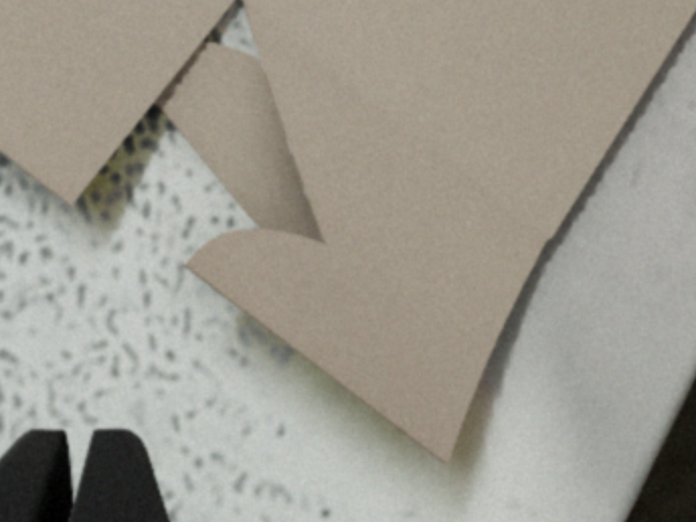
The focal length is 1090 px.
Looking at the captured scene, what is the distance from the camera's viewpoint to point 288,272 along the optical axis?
193mm

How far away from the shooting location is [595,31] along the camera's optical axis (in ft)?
0.78

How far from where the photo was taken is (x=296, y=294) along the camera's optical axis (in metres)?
0.19

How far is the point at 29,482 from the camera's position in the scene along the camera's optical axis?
0.215 feet

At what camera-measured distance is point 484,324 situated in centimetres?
21.2

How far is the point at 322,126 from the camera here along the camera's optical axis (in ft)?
0.69

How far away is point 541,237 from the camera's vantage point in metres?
0.23

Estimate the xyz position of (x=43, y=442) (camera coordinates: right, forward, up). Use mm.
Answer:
(-21, 72, -12)

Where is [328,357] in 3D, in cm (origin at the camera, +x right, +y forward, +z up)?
(-0.4, 18.8, -1.6)

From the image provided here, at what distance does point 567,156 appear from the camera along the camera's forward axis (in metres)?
0.23

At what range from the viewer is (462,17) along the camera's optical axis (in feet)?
0.75

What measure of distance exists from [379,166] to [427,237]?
0.02 m

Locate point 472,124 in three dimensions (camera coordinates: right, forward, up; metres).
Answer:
(0.024, 0.225, 0.027)
